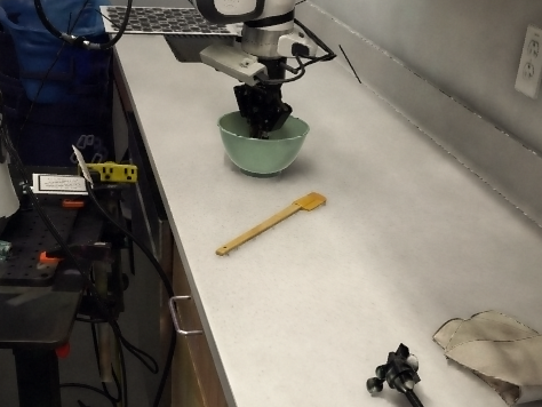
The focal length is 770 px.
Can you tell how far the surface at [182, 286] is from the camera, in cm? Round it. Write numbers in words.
one hundred thirty centimetres

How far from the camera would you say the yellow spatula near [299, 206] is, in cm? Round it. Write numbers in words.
one hundred twenty-nine centimetres

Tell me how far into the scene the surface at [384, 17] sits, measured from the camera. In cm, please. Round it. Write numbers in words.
one hundred ninety-seven centimetres

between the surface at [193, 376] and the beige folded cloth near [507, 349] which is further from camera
the surface at [193, 376]

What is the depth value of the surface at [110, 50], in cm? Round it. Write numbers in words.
two hundred seventy-one centimetres

